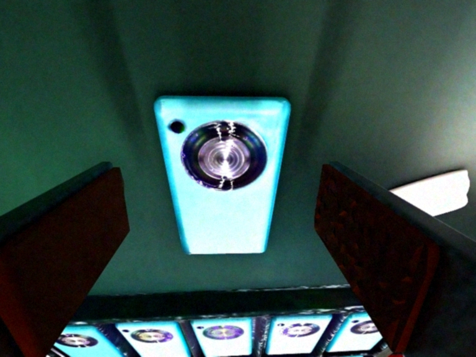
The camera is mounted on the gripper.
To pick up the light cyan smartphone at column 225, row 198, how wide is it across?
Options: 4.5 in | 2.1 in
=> 2.1 in
